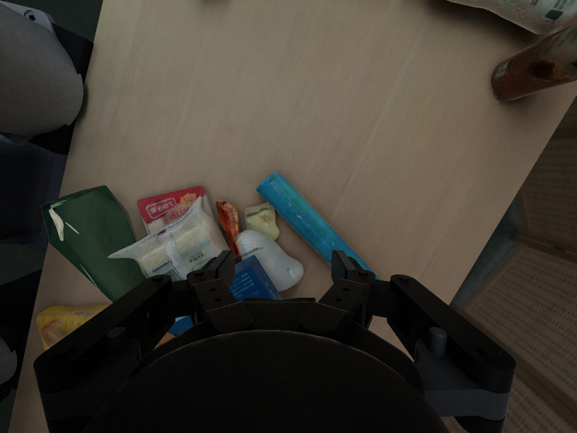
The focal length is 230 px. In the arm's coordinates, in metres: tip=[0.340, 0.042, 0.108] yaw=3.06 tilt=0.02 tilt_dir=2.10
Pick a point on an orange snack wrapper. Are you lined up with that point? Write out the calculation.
Orange snack wrapper: pixel (231, 231)
Spot straight below the gripper: (284, 213)
Gap right in the picture: about -0.083 m
Gap up in the picture: about -0.029 m
Picture right, in the arm's axes = (cos(yaw), sin(yaw)) = (cos(3.06), sin(3.06)) = (-0.997, 0.082)
Picture up, in the arm's axes = (-sin(yaw), cos(yaw)) = (-0.082, -0.997)
Move = gap right * picture right + gap up * picture up = -0.083 * (-0.997, 0.082) + (-0.029) * (-0.082, -0.997) = (0.085, 0.022) m
Goal = tip + move = (0.340, 0.042) + (0.085, 0.022) = (0.425, 0.064) m
Length of the move = sqrt(0.085^2 + 0.022^2) = 0.088 m
Lined up (within 0.02 m)? 0.088 >= 0.02, so no
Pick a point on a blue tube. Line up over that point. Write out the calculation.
Blue tube: pixel (279, 199)
Spot straight below the gripper: (284, 213)
Gap right in the picture: about -0.007 m
Gap up in the picture: about 0.023 m
Picture right, in the arm's axes = (cos(yaw), sin(yaw)) = (cos(3.06), sin(3.06)) = (-0.997, 0.082)
Picture up, in the arm's axes = (-sin(yaw), cos(yaw)) = (-0.082, -0.997)
Move = gap right * picture right + gap up * picture up = -0.007 * (-0.997, 0.082) + 0.023 * (-0.082, -0.997) = (0.005, -0.024) m
Goal = tip + move = (0.340, 0.042) + (0.005, -0.024) = (0.345, 0.018) m
Length of the move = sqrt(0.005^2 + (-0.024)^2) = 0.025 m
Lined up before moving (within 0.02 m)? 0.025 >= 0.02, so no
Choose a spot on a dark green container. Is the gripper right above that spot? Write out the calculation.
Dark green container: pixel (89, 219)
Spot straight below the gripper: (284, 213)
Gap right in the picture: about -0.261 m
Gap up in the picture: about 0.000 m
Picture right, in the arm's axes = (cos(yaw), sin(yaw)) = (cos(3.06), sin(3.06)) = (-0.997, 0.082)
Picture up, in the arm's axes = (-sin(yaw), cos(yaw)) = (-0.082, -0.997)
Move = gap right * picture right + gap up * picture up = -0.261 * (-0.997, 0.082) + 0.000 * (-0.082, -0.997) = (0.260, -0.021) m
Goal = tip + move = (0.340, 0.042) + (0.260, -0.021) = (0.600, 0.021) m
Length of the move = sqrt(0.260^2 + (-0.021)^2) = 0.261 m
Lined up (within 0.02 m)? 0.261 >= 0.02, so no
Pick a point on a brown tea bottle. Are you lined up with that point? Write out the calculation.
Brown tea bottle: pixel (530, 72)
Spot straight below the gripper: (284, 213)
Gap right in the picture: about 0.319 m
Gap up in the picture: about 0.189 m
Picture right, in the arm's axes = (cos(yaw), sin(yaw)) = (cos(3.06), sin(3.06)) = (-0.997, 0.082)
Picture up, in the arm's axes = (-sin(yaw), cos(yaw)) = (-0.082, -0.997)
Move = gap right * picture right + gap up * picture up = 0.319 * (-0.997, 0.082) + 0.189 * (-0.082, -0.997) = (-0.334, -0.162) m
Goal = tip + move = (0.340, 0.042) + (-0.334, -0.162) = (0.006, -0.120) m
Length of the move = sqrt((-0.334)^2 + (-0.162)^2) = 0.371 m
Lined up (within 0.02 m)? 0.371 >= 0.02, so no
